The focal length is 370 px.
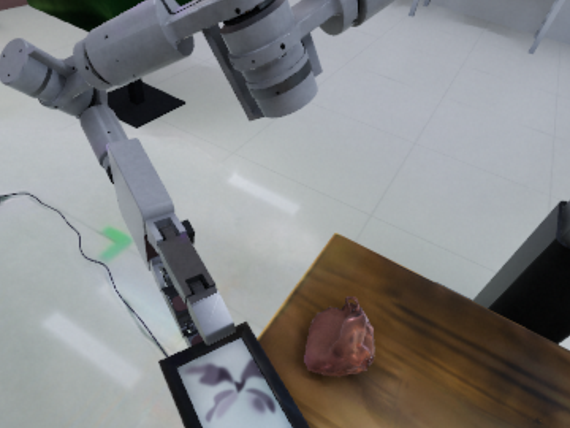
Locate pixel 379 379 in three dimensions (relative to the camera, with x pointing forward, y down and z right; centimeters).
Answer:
(45.2, 21.1, 11.9)

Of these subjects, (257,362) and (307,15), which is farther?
(307,15)

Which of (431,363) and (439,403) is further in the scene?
(431,363)

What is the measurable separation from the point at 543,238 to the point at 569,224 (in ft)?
0.19

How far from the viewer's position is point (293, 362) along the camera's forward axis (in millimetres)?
454

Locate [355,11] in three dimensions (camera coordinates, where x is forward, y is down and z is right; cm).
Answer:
(48.3, -24.4, 8.7)

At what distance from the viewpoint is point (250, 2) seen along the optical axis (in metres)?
0.42

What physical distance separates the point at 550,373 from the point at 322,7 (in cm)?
55.9

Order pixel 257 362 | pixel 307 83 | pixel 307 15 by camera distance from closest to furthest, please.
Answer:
pixel 257 362 → pixel 307 15 → pixel 307 83

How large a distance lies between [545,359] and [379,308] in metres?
0.24

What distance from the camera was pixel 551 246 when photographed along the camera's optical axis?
631mm

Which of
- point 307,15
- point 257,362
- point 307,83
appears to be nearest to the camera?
point 257,362

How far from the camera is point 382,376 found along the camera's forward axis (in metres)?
0.46

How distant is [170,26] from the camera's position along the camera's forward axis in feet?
1.50

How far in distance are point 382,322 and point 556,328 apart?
0.43 m

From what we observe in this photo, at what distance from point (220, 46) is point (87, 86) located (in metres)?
0.20

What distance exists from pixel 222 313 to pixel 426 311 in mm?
315

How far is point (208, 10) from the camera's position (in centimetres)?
43.7

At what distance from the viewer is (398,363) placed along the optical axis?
18.56 inches

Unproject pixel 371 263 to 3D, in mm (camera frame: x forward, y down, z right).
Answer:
(594, 85, 139)

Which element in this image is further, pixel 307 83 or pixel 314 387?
pixel 307 83

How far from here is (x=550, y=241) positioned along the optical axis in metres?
0.64

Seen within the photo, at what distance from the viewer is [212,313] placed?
1.274 feet
